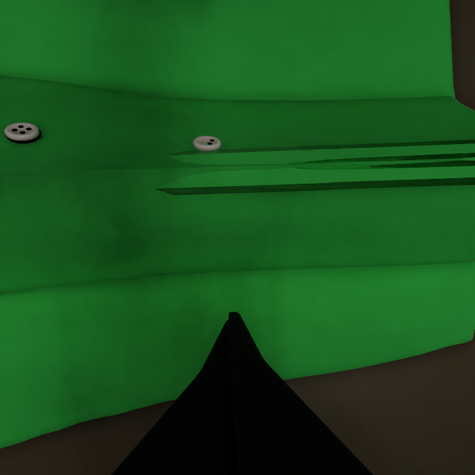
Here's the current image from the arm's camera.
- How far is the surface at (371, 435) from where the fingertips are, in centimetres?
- around 13.1 cm
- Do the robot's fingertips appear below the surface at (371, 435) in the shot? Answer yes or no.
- no
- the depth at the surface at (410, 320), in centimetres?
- around 17.7 cm
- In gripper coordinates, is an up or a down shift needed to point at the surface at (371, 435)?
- down
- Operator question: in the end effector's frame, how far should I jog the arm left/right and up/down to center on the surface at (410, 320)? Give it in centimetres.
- right 9.2 cm, then down 3.9 cm
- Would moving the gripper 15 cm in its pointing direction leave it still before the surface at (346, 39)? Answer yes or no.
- no
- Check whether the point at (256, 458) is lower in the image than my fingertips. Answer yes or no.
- yes
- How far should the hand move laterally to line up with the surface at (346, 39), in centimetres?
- right 5.9 cm
